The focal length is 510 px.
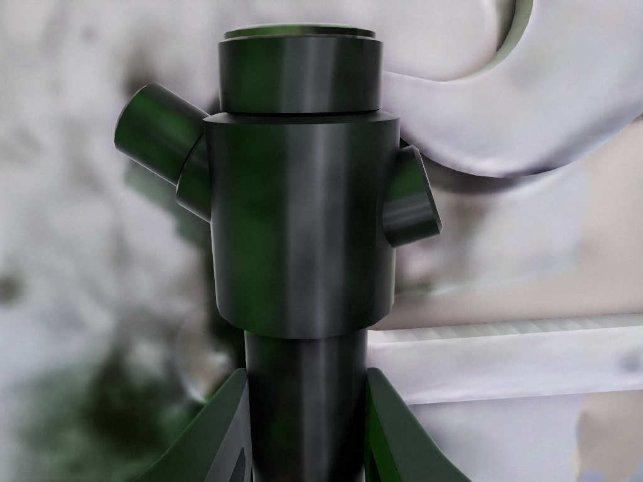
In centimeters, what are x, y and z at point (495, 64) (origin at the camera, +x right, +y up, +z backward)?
(3.2, 3.2, -9.3)

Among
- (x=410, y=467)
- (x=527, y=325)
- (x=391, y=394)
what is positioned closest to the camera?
(x=410, y=467)

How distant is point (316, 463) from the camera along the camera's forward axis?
0.306 ft

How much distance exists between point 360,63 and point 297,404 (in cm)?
5.7

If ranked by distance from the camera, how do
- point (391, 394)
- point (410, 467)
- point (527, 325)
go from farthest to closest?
point (527, 325), point (391, 394), point (410, 467)

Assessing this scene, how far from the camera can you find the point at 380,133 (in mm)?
76

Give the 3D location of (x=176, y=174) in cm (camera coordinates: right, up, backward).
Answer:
(-2.5, 1.1, -8.6)

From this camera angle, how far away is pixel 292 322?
0.262ft

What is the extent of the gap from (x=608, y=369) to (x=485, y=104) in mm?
66

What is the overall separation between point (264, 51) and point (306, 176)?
0.018m

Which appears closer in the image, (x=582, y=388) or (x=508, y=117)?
(x=508, y=117)

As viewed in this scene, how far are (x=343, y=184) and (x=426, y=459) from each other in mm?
40

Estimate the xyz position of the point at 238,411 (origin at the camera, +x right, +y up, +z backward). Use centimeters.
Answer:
(-1.4, -2.9, -8.6)

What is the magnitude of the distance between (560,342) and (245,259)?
74mm

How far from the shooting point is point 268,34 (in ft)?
0.236

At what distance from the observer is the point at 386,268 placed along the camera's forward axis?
0.085m

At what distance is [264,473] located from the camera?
0.322 ft

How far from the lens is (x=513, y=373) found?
0.114 m

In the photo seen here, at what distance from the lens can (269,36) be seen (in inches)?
2.82

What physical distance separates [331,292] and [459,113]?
0.140ft

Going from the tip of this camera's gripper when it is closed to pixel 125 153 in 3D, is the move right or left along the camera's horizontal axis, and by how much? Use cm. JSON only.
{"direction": "left", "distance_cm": 3.1}

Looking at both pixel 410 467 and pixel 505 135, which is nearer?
pixel 410 467

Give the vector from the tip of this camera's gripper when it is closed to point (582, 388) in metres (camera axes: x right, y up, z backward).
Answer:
(0.062, -0.002, -0.009)

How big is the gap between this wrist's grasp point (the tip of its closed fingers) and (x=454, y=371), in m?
0.033

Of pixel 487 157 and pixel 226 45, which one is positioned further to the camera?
pixel 487 157

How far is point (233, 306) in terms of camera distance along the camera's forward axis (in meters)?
0.084
